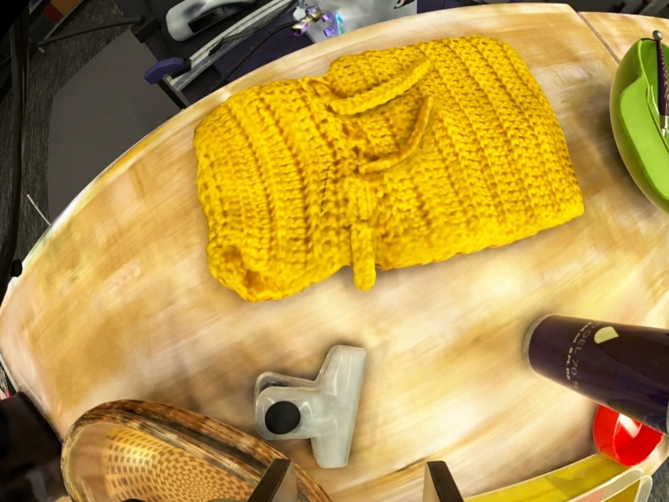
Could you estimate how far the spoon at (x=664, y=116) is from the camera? Its depth is about 5.5in.
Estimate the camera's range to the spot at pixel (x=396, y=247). Approximately 7.0in.
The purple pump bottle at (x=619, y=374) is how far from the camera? Looks like 3.3in.
